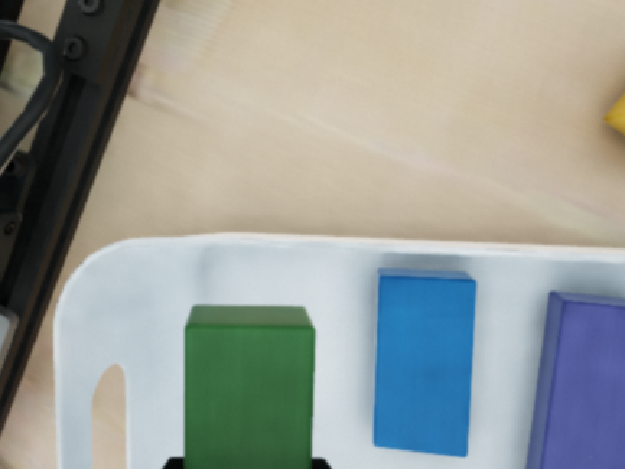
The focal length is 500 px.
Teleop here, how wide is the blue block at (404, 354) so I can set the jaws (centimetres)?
Around 3 cm, I'd say.

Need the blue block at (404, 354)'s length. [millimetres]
Probably 62 mm.

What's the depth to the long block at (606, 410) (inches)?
About 6 in.

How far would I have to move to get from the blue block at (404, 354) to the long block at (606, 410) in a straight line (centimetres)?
I'd say 6 cm.

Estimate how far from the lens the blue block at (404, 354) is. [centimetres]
The camera is 17 cm from the blue block at (404, 354).

